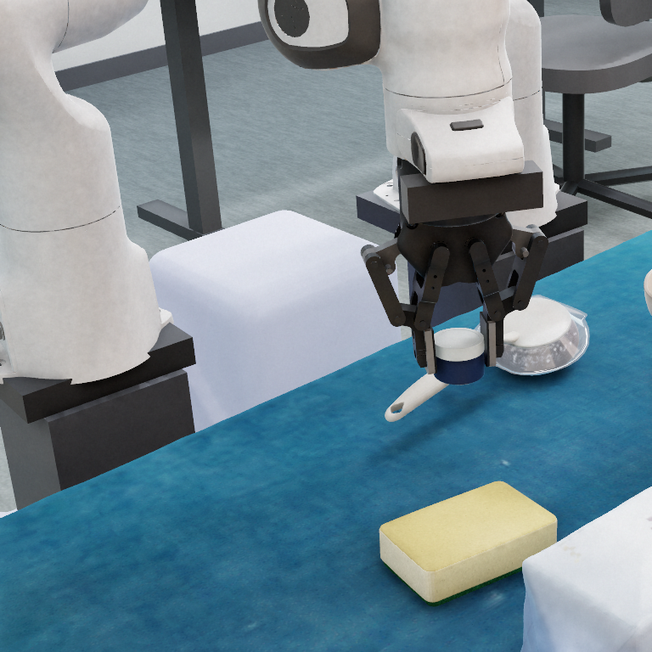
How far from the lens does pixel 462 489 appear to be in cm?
106.9

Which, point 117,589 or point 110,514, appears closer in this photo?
point 117,589

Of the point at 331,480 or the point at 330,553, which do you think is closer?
the point at 330,553

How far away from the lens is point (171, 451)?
3.798 ft

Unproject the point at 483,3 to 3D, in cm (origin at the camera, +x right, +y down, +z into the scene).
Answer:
(10.1, -20.7, 89.5)

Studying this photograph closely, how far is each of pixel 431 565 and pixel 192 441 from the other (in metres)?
0.308

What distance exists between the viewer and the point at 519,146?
89.2 cm

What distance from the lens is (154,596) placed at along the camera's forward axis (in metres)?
0.975

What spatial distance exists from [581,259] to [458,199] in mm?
668

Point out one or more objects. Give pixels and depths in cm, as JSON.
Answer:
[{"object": "small dark container", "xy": [451, 373], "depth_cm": 103.4}, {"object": "yellow sponge", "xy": [486, 515], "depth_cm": 97.7}]

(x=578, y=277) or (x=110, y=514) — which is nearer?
(x=110, y=514)

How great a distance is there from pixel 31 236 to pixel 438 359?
387mm

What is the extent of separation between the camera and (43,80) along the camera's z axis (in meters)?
1.128

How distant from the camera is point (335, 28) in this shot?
3.032 ft

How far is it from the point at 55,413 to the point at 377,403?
28.7 centimetres

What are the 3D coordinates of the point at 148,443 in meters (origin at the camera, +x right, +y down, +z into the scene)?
(-0.164, 0.109, 1.293)

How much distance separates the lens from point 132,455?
1.287 m

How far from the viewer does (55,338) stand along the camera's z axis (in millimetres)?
1230
